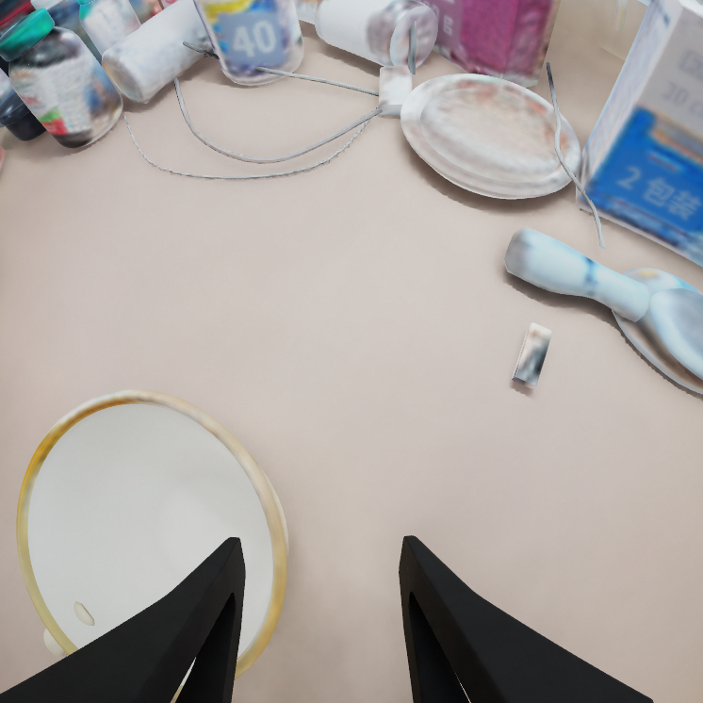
Relative to the camera, is the spot at column 199, row 37 farther off than the pill bottle at column 68, row 95?
=> Yep.
Relative to the camera, is the spot at column 454, row 167 farther off than the spot at column 108, row 567?
=> Yep.
Relative to the camera, is the spot at column 636, row 283 farther off than the round white rimmed dish at column 482, row 148?
=> Nope.
i need the depth for the spot at column 190, row 430
=> 12.3 centimetres.
What depth would a depth sensor at the camera report for the spot at column 161, row 566?
=> 14.1 centimetres.
I need the actual distance from the pill bottle at column 68, row 95 to the round white rimmed dish at column 482, row 148, not the on-screen one.
=> 26.3 centimetres.
Let me know whether the spot at column 153, row 596 is farther from the camera than 30 centimetres.
=> Nope.
Give me the direct distance from the spot at column 190, row 430 to the spot at column 454, row 167.
=> 16.8 centimetres.
